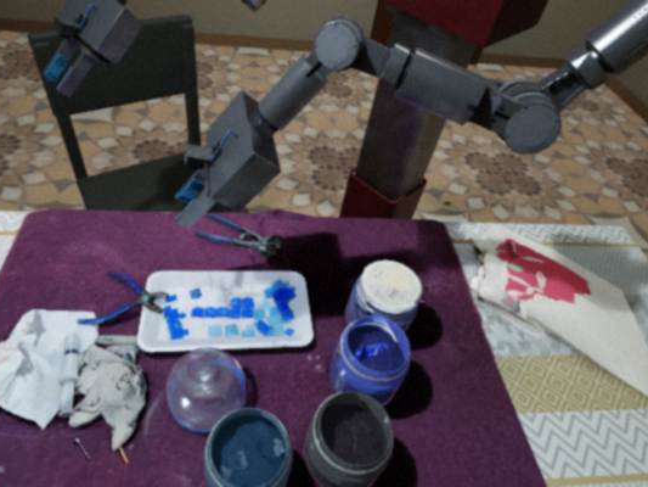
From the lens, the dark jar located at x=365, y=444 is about 59.8 cm away.
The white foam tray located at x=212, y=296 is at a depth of 78.2 cm.
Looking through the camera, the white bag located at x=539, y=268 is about 86.1 cm away.
